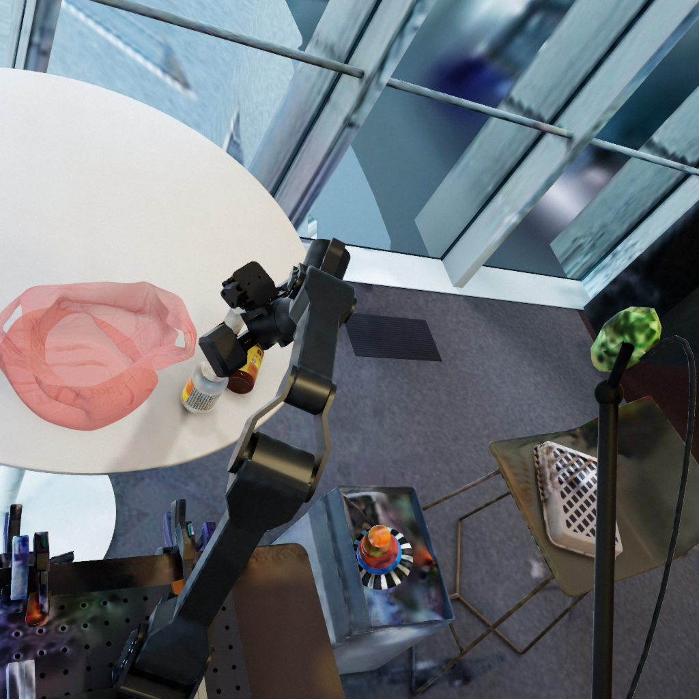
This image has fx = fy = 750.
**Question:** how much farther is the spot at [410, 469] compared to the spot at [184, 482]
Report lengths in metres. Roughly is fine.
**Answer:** 0.5

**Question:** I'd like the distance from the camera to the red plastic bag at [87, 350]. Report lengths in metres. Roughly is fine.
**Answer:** 1.2

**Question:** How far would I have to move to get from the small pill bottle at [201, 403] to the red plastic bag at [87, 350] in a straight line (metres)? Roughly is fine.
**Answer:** 0.2

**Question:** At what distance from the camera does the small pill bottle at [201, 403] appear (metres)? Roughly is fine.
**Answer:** 1.2

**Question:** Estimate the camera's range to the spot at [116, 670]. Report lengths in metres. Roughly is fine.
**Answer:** 0.8

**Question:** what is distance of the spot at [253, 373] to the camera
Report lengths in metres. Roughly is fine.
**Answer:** 1.2

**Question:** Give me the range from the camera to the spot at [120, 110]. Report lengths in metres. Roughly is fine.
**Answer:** 1.5

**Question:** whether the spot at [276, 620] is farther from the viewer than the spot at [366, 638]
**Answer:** no

